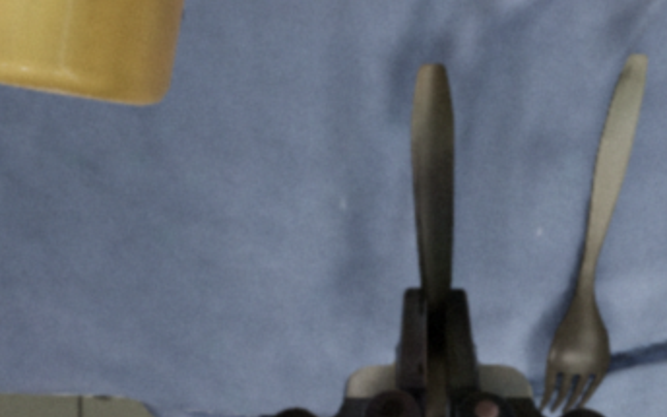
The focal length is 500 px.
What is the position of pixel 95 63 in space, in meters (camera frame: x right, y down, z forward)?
(-0.010, -0.006, 0.023)

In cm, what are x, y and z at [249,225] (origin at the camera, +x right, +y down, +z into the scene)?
(-3.3, 0.6, 22.4)

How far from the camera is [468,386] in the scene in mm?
118

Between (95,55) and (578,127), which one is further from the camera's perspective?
(578,127)

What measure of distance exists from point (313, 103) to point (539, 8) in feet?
0.300

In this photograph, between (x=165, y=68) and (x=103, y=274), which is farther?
(x=103, y=274)

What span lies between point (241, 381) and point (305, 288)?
0.065m

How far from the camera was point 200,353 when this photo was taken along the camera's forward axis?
0.862ft

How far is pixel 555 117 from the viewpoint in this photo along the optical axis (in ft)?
0.604

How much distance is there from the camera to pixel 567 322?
215 mm

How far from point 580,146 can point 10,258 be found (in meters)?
0.243

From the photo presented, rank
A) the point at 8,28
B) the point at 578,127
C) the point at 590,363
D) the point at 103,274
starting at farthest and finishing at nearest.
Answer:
the point at 103,274 > the point at 590,363 > the point at 578,127 > the point at 8,28

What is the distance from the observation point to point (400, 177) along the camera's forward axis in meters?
0.206

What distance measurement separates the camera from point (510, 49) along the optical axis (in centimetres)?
17.3

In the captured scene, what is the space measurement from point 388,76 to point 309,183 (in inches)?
2.23

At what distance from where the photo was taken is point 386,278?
0.228 m

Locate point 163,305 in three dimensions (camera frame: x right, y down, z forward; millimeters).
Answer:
(-72, 41, 251)

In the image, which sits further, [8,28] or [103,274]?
[103,274]

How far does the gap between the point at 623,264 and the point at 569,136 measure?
2.74 inches

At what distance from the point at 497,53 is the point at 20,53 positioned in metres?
0.176

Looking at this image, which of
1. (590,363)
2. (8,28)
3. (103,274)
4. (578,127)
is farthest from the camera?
(103,274)

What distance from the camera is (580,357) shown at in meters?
0.217

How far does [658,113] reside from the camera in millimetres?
177
